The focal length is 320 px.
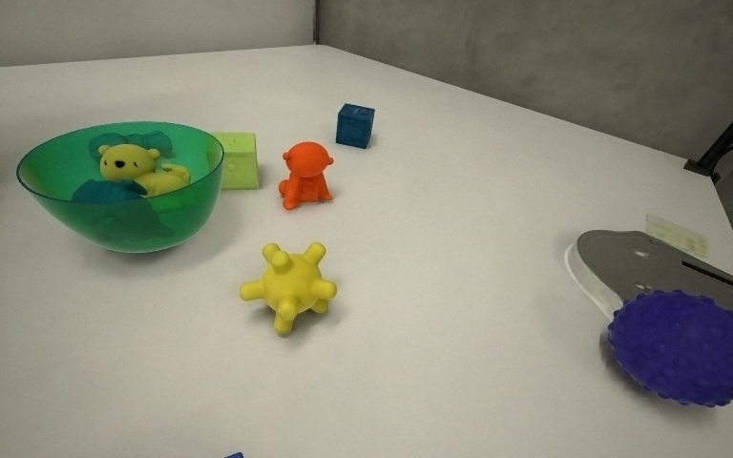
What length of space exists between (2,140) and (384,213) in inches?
20.14

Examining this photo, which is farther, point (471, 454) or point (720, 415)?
point (720, 415)

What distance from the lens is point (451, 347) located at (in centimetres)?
27.5

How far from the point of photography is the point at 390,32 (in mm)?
1044

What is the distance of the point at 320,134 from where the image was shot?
0.578 meters

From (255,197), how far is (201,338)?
19.8 centimetres

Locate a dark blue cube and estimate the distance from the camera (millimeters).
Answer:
(360, 123), 528 millimeters

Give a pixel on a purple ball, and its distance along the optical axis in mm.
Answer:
(685,370), 222 mm

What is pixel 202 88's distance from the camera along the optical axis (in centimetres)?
67.5

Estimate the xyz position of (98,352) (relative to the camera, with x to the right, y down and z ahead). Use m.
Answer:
(-0.193, 0.089, 0.231)

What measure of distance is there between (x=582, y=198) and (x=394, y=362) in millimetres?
452

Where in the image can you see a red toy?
[309, 183]

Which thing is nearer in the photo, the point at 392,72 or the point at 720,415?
the point at 720,415

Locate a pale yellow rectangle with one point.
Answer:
(662, 225)

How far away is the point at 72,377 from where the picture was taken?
0.710 ft

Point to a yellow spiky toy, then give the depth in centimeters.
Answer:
(279,287), 24.0 centimeters

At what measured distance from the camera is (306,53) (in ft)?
3.458

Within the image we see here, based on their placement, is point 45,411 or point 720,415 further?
point 720,415

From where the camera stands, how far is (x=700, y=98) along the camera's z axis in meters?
0.701

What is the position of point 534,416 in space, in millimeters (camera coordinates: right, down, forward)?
(125, 140, 239)

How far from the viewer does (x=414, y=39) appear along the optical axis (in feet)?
3.308

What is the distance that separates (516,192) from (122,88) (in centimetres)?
74.6
